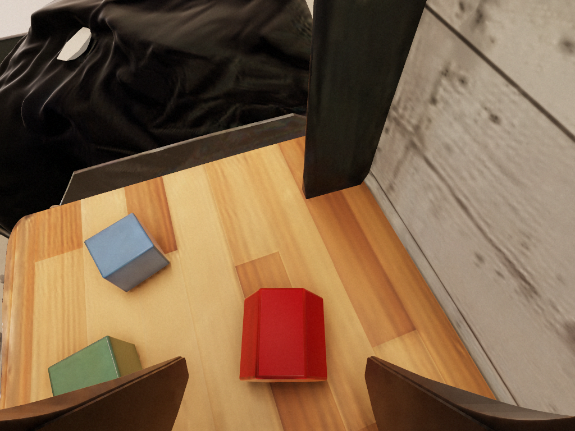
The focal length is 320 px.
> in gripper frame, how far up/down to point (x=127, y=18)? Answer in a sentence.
The up/down offset of point (x=127, y=18) from the tool axis, in the gripper's frame, is 13.9 centimeters up.
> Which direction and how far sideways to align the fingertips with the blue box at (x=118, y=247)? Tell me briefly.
9.0 centimeters left, more or less.
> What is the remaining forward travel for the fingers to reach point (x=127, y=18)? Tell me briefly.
Roughly 28.0 centimeters.
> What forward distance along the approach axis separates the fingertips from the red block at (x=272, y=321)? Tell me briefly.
2.5 centimeters.
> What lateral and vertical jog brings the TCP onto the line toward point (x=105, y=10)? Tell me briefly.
17.7 centimeters left and 14.7 centimeters up, then it's aligned.
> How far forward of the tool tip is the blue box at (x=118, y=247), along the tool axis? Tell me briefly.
6.6 centimeters in the pointing direction.
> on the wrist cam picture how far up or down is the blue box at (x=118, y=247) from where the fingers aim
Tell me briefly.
1.2 centimeters up.
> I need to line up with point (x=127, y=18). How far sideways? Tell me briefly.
Roughly 15.2 centimeters left.
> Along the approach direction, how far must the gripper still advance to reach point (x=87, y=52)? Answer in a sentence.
It's 27.8 centimeters.
